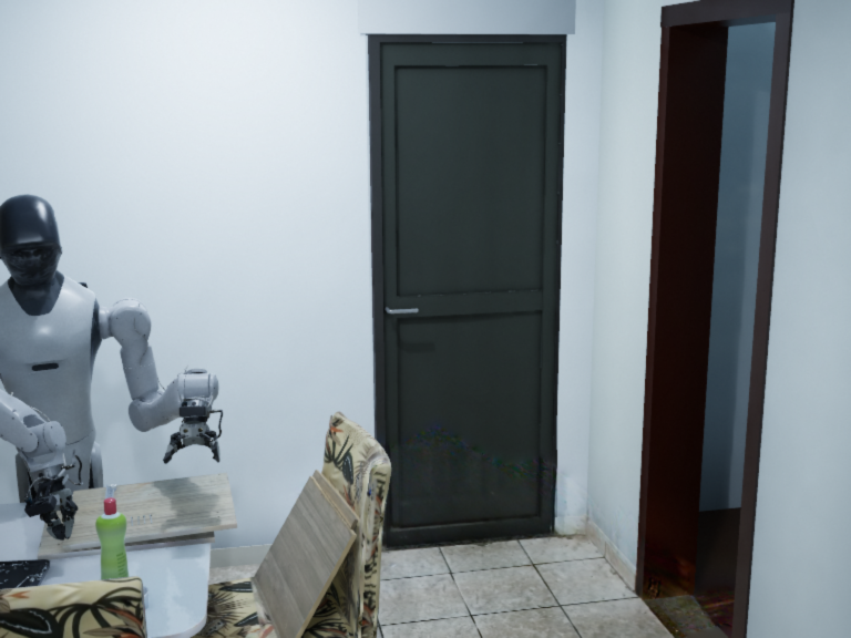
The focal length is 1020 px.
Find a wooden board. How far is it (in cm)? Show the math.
Pixel: (294, 575)
Edges: (272, 616), (333, 505)
Size in the image = sqrt((333 - 272)^2 + (616 - 505)^2) = 127 px
Real size ≈ 34.6 cm
Depth = focal length * real size / size in the image = 1020 * 34.6 / 127 = 277.9 cm
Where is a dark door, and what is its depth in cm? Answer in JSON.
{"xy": [378, 197], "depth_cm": 394.5}
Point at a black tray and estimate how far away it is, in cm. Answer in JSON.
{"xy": [12, 575], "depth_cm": 245.3}
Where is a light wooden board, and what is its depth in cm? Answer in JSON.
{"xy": [184, 517], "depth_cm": 270.2}
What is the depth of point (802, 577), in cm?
277.3
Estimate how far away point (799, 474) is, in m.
2.763
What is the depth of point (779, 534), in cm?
287.8
